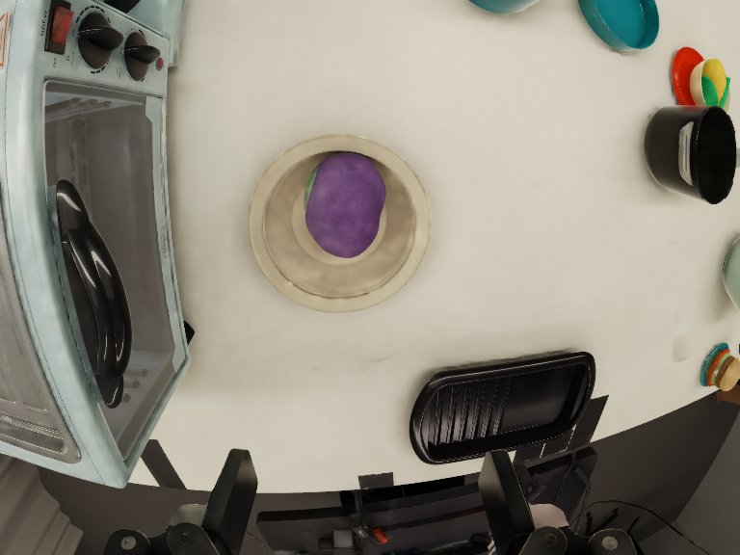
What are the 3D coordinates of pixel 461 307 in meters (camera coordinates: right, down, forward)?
(0.098, 0.033, 0.389)

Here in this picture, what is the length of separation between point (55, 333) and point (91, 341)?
2.2 cm

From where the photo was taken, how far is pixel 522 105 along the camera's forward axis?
1.044ft

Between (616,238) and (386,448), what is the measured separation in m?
0.396

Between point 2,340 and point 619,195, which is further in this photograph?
point 619,195

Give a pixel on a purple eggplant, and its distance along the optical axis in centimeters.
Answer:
(350, 181), 26.8 centimeters

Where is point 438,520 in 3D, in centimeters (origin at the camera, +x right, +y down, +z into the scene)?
(11.2, 39.6, 50.4)

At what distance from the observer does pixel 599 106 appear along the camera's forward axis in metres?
0.322

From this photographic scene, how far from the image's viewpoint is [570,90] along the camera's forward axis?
31.4 centimetres

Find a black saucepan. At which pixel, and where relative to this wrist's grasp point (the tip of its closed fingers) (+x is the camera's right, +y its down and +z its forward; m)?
[702, 136], offset (0.425, -0.246, 0.178)

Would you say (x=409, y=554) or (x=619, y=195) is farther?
(x=409, y=554)

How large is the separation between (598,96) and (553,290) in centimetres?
22.9

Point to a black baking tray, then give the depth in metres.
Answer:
(463,414), 0.441 metres

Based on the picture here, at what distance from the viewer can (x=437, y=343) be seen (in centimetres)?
40.2

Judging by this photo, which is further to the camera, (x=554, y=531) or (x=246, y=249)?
(x=246, y=249)

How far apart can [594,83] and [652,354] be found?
0.414 meters

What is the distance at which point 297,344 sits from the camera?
0.386 meters

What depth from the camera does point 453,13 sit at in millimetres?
282

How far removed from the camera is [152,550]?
0.072 metres

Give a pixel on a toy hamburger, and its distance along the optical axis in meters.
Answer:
(716,375), 0.459 meters

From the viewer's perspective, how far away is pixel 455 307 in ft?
1.273
